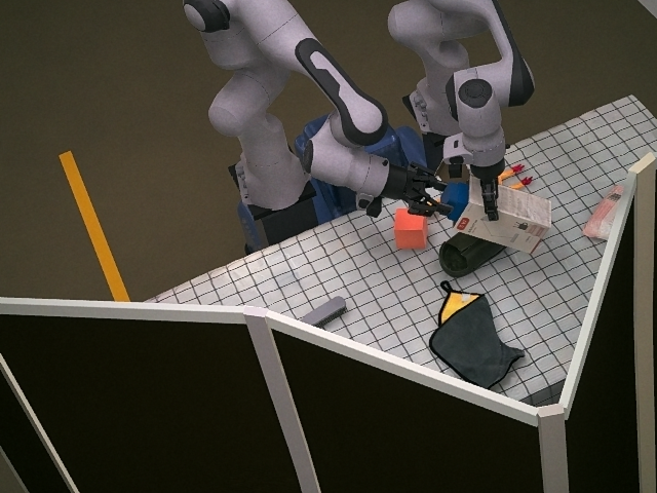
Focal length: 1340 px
Of the gray brush at (321, 312) and the spot at (390, 373), which has the smaller depth? Answer: spot at (390, 373)
Tell me the distance from the viewpoint to the orange red cube block at (413, 234). In feet, please. Number only. Answer: 10.4
Is the spot at (620, 491) at a shallower depth than the spot at (357, 358)? Reply YES or NO. Answer: NO.
How far off is the gray brush at (321, 312) from the orange red cube block at (413, 234), in feet? Number only. Answer: 1.0
Do you think the spot at (109, 388) or the spot at (366, 349) is closer to the camera? Answer: spot at (366, 349)
